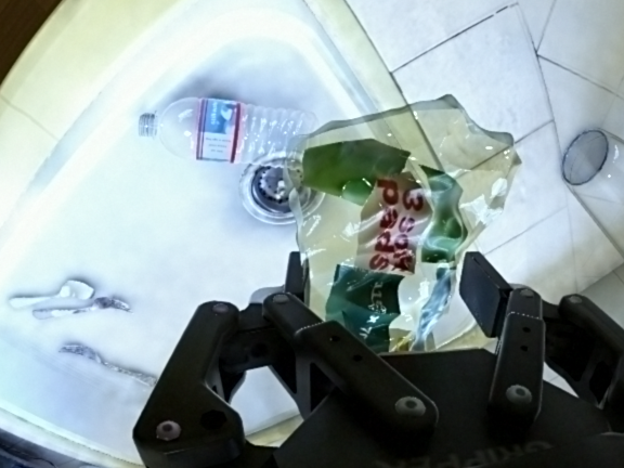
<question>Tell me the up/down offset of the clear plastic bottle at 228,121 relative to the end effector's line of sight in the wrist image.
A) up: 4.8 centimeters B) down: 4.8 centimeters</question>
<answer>A</answer>
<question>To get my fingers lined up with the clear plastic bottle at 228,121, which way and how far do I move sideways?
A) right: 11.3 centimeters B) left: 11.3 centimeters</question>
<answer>B</answer>
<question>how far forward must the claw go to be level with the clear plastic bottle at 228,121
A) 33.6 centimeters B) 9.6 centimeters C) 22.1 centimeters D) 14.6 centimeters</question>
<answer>C</answer>
